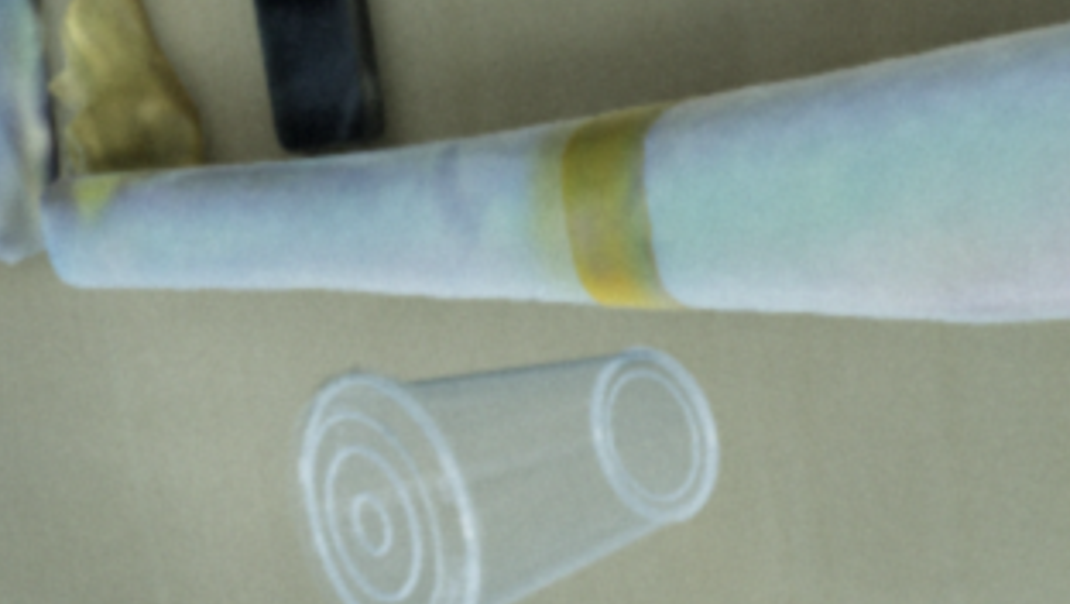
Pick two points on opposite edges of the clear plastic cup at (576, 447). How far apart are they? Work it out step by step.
Physical size: about 6.7 cm
Edges: (548, 360), (610, 552)
Size in pixels = sqrt((610 - 548)^2 + (552 - 360)^2) = 202 px
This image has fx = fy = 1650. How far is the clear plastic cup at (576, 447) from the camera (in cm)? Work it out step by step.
Depth = focal length * physical size / size in pixels = 1650 * 6.7 / 202 = 54.7 cm
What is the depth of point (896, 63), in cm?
39.1
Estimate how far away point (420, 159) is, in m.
0.559
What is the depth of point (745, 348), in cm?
54.6
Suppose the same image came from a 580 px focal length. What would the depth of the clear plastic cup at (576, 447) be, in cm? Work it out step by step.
Depth = focal length * physical size / size in pixels = 580 * 6.7 / 202 = 19.2 cm
